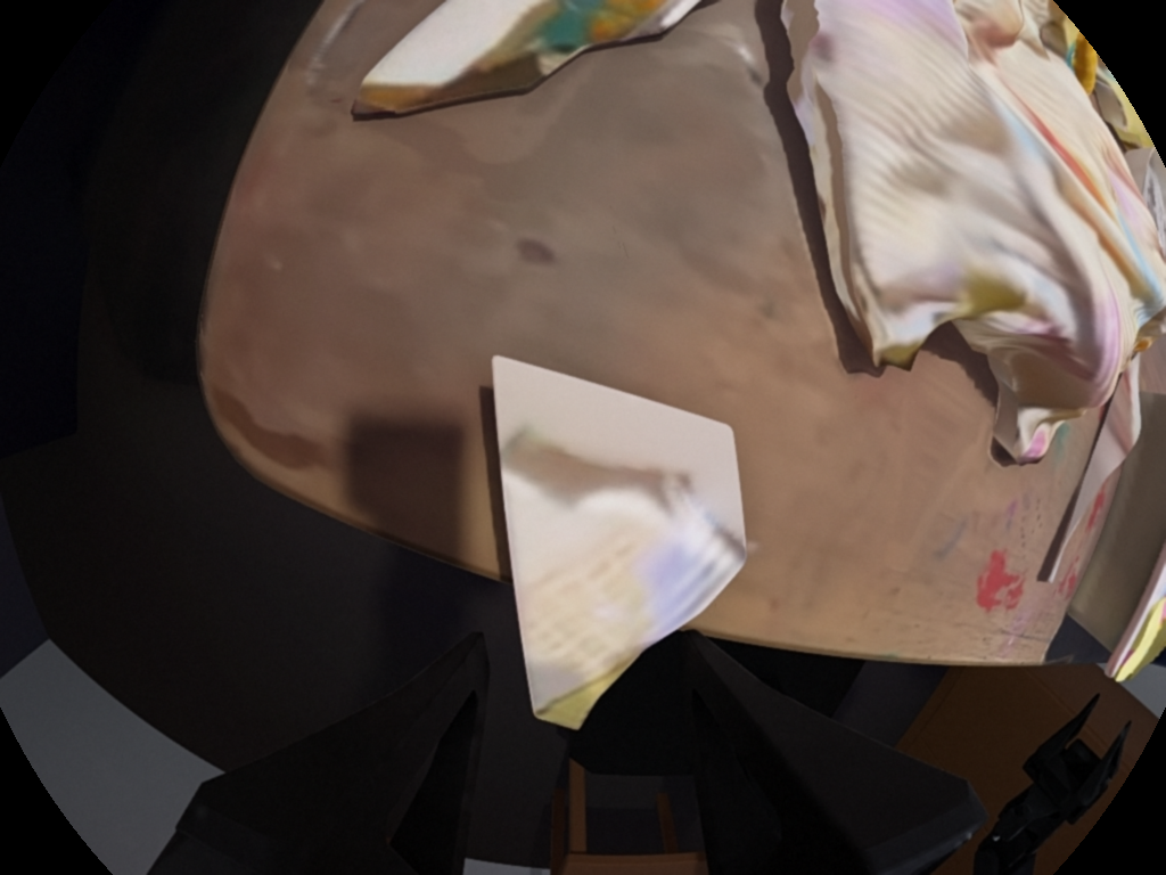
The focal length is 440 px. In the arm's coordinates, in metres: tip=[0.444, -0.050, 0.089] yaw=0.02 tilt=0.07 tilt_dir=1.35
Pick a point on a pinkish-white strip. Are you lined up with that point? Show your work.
Pinkish-white strip: at (1076, 515)
Where the gripper would land: (582, 594)
Offset right in the picture ≈ 0.250 m
Offset up in the picture ≈ 0.004 m
Picture right, in the arm's axes = (cos(yaw), sin(yaw)) = (cos(0.02), sin(0.02)) = (1.000, 0.020)
Picture up, in the arm's axes = (-sin(yaw), cos(yaw)) = (-0.020, 1.000)
Move = offset right × picture right + offset up × picture up = 0.250 × (1.000, 0.020) + 0.004 × (-0.020, 1.000) = (0.250, 0.009) m
Target = tip + move = (0.444, -0.050) + (0.250, 0.009) = (0.694, -0.041) m
Length of the move = √(0.250² + 0.009²) = 0.250 m
Lined up (within 0.02 m)? 0.250 ≥ 0.02, so no
